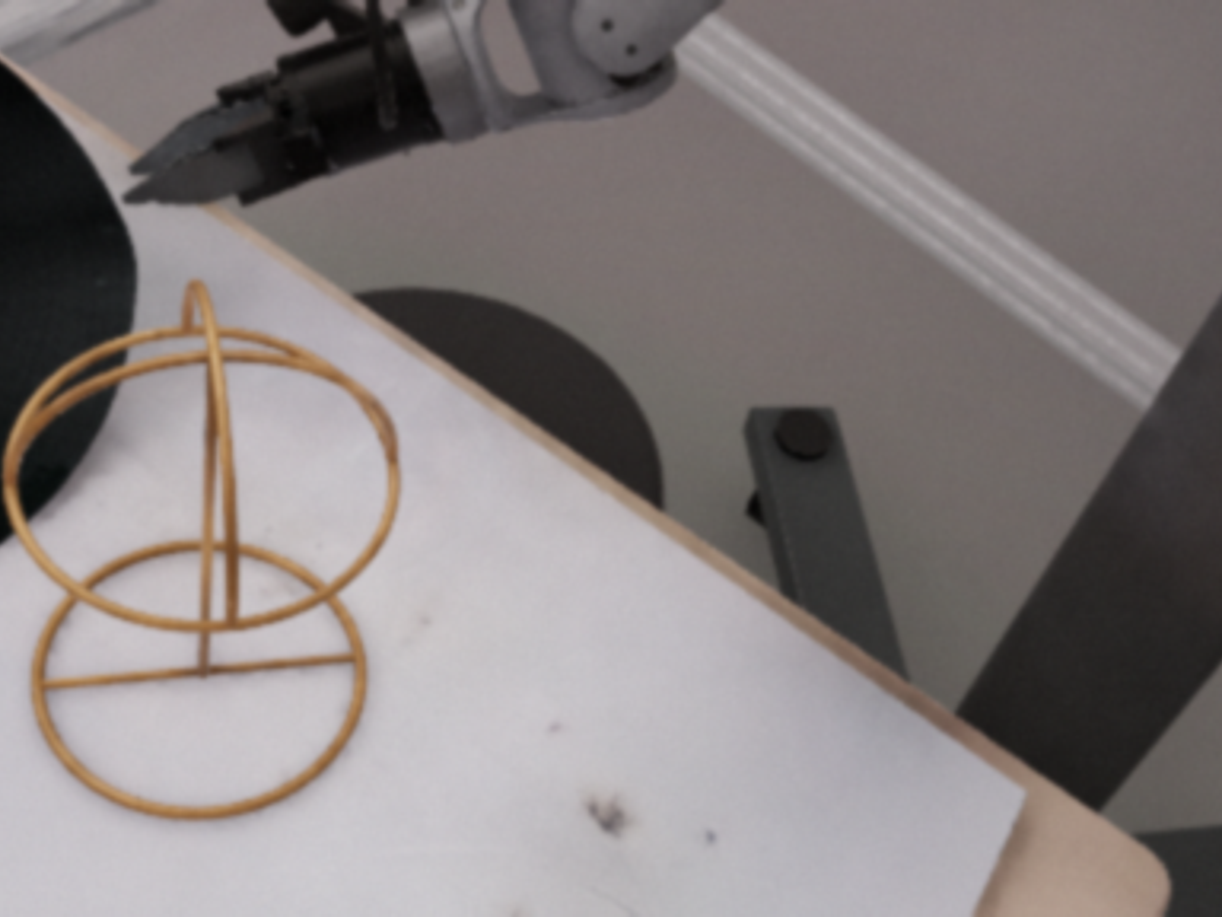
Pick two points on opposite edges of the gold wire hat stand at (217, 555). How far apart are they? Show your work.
True size ≈ 14.2 cm
Endpoints: (10, 520), (355, 579)
Size in the image = √((355 - 10)² + (579 - 520)²) = 350 px
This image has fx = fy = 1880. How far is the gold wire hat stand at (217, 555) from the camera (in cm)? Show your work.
Distance = focal length · true size / size in the image = 1880 · 14.2 / 350 = 76.3 cm
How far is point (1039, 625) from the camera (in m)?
1.193
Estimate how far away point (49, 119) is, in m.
0.948
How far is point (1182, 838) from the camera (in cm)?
163.1
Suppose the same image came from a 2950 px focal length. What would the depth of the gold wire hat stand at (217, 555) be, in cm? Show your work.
Distance = focal length · true size / size in the image = 2950 · 14.2 / 350 = 119.7 cm
